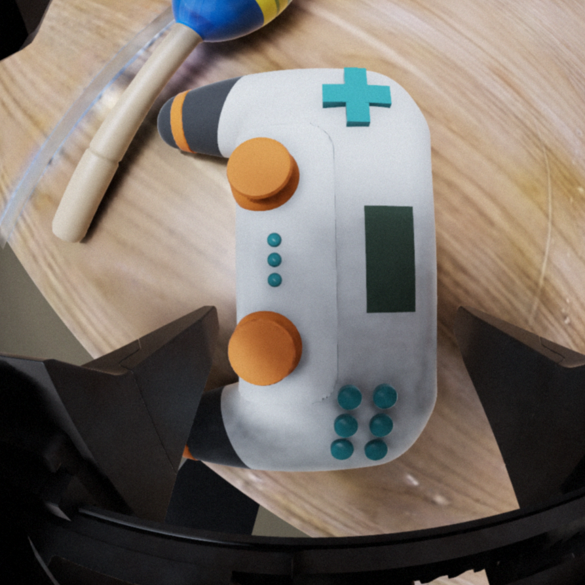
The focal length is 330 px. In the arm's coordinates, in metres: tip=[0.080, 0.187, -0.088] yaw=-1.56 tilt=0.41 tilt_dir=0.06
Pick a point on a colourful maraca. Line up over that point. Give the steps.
Colourful maraca: at (245, 5)
Where the gripper would land: (338, 318)
Offset right in the image ≈ -0.039 m
Offset up in the image ≈ 0.133 m
Image right, in the arm's axes = (cos(yaw), sin(yaw)) = (cos(-1.56), sin(-1.56)) = (0.011, -1.000)
Image up, in the arm's axes = (-sin(yaw), cos(yaw)) = (1.000, 0.011)
Move = offset right × image right + offset up × image up = -0.039 × (0.011, -1.000) + 0.133 × (1.000, 0.011) = (0.133, 0.040) m
Goal = tip + move = (0.080, 0.187) + (0.133, 0.040) = (0.213, 0.227) m
Length of the move = √(0.133² + 0.040²) = 0.139 m
Lined up to begin with (within 0.02 m)? 0.139 ≥ 0.02, so no
